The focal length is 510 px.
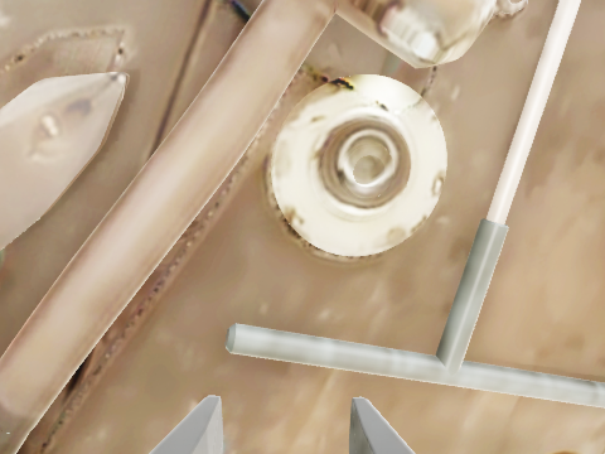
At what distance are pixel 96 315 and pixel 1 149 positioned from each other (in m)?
0.06

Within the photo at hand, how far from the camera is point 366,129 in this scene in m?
0.17

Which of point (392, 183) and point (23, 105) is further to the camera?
point (392, 183)

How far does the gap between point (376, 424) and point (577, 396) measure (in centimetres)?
16.3

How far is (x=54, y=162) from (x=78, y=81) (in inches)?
0.97

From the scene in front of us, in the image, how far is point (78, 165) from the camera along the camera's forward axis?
0.15 m

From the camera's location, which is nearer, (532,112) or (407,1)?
(407,1)

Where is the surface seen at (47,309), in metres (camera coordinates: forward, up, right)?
(0.154, -0.025, -0.078)

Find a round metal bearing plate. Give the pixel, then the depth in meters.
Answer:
[358,151], 0.169 meters

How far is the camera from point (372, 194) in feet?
0.57

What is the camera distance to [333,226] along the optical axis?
18.0 centimetres

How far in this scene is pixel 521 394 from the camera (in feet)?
0.69

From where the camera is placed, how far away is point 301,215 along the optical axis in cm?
17.7

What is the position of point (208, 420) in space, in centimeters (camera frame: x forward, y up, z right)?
(9.2, -3.5, -1.7)

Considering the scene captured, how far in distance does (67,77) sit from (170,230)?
0.172 feet

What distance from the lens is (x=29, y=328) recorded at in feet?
0.51

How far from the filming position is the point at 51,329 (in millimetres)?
154

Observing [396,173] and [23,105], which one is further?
[396,173]
